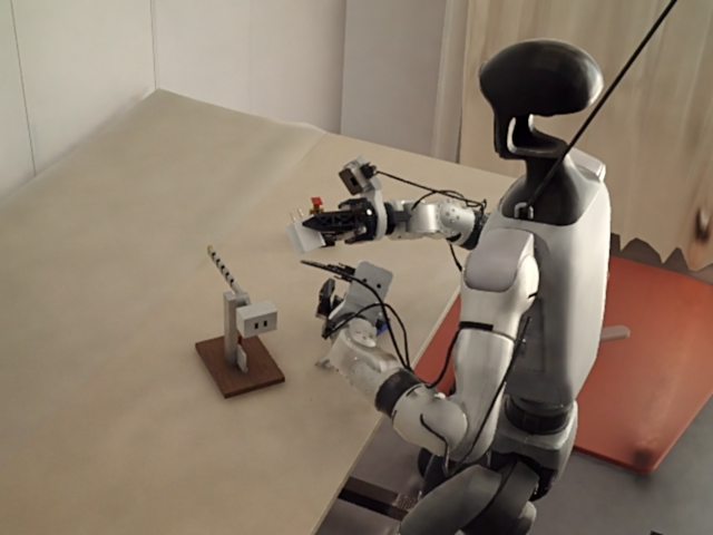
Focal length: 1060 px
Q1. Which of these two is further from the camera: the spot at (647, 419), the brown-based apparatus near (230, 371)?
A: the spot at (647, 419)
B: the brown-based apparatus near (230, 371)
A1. A

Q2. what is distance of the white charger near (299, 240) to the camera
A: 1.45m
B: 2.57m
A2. A

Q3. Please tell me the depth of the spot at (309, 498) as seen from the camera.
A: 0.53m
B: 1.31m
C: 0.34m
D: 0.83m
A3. B

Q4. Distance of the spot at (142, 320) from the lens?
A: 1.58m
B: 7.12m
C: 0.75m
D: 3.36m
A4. A

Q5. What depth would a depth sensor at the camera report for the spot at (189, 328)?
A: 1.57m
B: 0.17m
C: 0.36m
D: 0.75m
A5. A

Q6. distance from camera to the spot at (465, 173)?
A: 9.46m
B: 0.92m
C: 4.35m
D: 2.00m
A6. D

